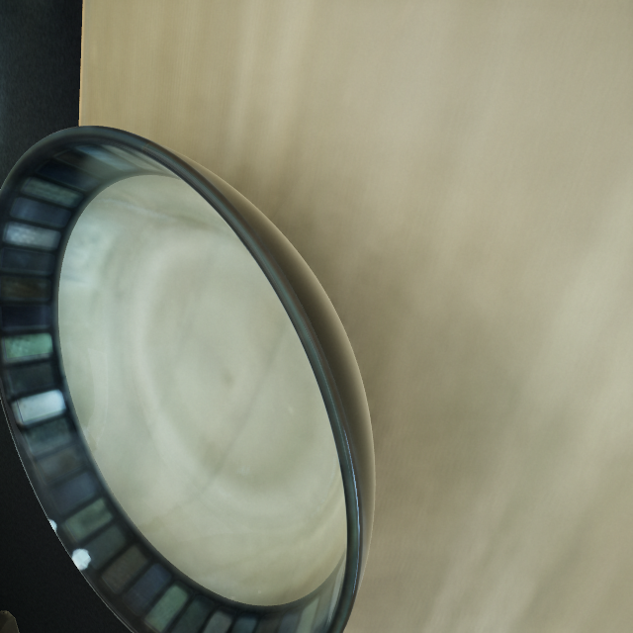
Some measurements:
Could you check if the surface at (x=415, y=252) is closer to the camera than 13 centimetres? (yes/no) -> No.
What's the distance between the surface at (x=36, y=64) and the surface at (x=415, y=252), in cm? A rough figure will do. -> About 173 centimetres, straight-line.
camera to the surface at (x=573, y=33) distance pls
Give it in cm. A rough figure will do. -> About 17 centimetres from the camera.
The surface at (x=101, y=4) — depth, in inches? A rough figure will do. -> Close to 11 inches.
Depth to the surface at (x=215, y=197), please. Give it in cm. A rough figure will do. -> Approximately 18 centimetres.
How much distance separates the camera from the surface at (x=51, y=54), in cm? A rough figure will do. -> Estimated at 162 centimetres.
